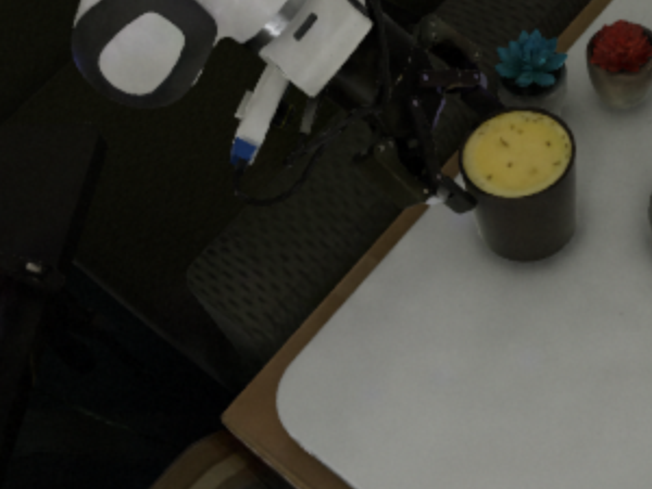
Input: i need the depth for the red succulent at column 618, row 66
Answer in centimetres. Round it.
Output: 83 cm
Input: distance from camera to the candle at column 498, row 153, in centimetres? Round it.
Output: 77 cm
Input: Next: the blue succulent at column 542, row 85 or pixel column 211, row 409, which is closer to the camera?
Output: the blue succulent at column 542, row 85
